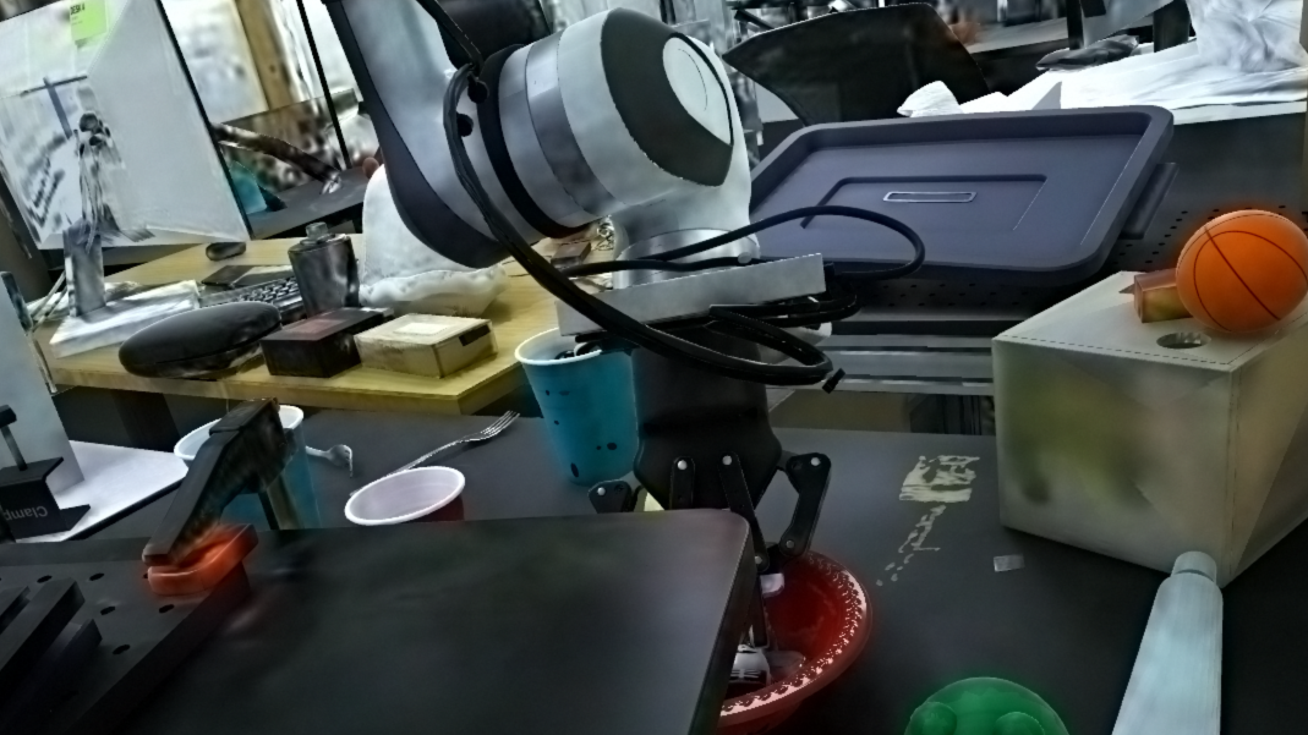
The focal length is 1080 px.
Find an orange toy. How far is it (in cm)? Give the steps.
Location: (1268, 252)
Opposite edges: (1244, 210), (1244, 332)
Size in pixels = 332 − 210 = 122 px
Actual size ≈ 6.2 cm
Depth = focal length × actual size ÷ size in pixels = 1080 × 6.2 ÷ 122 = 54.9 cm
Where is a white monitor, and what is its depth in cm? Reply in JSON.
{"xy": [86, 84], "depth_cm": 158.6}
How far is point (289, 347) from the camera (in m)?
1.28
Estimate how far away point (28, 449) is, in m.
1.38
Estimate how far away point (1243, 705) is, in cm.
50.6
